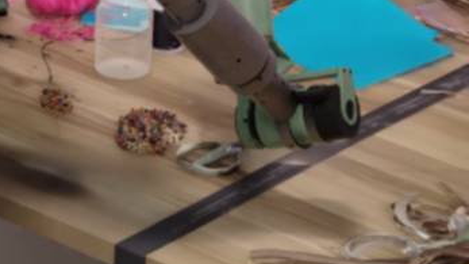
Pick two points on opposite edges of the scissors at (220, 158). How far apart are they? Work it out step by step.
Physical size ~ 8.9 cm
Edges: (176, 160), (244, 158)
Apparent size = sqrt((244 - 176)**2 + (160 - 158)**2) = 68 px
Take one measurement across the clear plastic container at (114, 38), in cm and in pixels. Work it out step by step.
Physical size ~ 8.0 cm
Edges: (94, 30), (152, 32)
Apparent size = sqrt((152 - 94)**2 + (32 - 30)**2) = 58 px
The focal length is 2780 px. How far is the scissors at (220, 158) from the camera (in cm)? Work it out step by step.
Distance = focal length * physical size / apparent size = 2780 * 8.9 / 68 = 363.9 cm
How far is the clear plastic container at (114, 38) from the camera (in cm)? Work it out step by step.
Distance = focal length * physical size / apparent size = 2780 * 8.0 / 58 = 383.4 cm
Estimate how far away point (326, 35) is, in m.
3.95
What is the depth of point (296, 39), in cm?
394.5
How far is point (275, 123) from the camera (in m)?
3.27
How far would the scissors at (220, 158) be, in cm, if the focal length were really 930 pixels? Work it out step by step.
Distance = focal length * physical size / apparent size = 930 * 8.9 / 68 = 121.7 cm
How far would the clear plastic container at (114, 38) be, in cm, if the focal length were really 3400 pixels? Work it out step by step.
Distance = focal length * physical size / apparent size = 3400 * 8.0 / 58 = 469.0 cm
